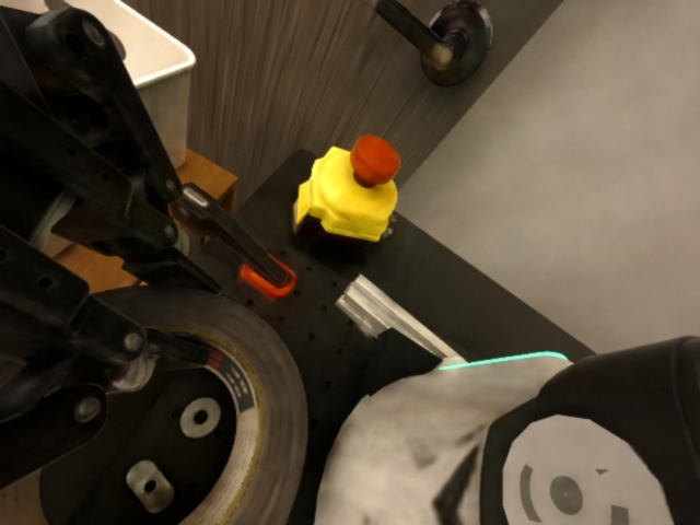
1. What's the camera depth reading for the point at (53, 368)?
1) 70 mm
2) 572 mm
3) 284 mm
4) 141 mm
1
2. What depth does the camera see the washer at (195, 428) at?
1) 148 mm
2) 85 mm
1
3. Can you tell how far the point at (231, 488) is from the camera?
1) 109 mm
2) 155 mm
3) 54 mm
4) 76 mm
1
